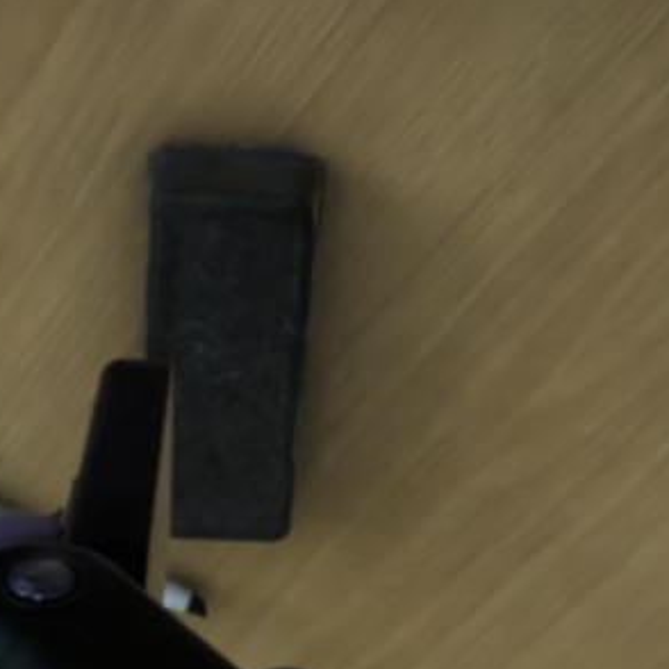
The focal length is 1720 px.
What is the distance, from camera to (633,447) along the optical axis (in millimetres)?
567

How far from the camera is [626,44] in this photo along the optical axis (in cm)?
48.8

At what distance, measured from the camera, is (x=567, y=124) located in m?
0.50

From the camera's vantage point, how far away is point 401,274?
0.53m

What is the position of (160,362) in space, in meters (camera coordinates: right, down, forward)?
(-0.016, 0.003, 0.156)

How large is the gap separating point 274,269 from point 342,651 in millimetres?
179

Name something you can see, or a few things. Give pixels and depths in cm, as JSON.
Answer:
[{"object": "black duster", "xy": [235, 472], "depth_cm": 53.4}]

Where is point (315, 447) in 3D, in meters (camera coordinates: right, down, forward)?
(-0.006, 0.037, 0.565)

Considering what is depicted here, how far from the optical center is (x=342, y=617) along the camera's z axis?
1.988 ft

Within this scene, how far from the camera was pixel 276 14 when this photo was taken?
0.48 m

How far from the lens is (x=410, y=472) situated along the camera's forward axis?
0.57 metres

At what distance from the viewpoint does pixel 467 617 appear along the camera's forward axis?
0.61 meters
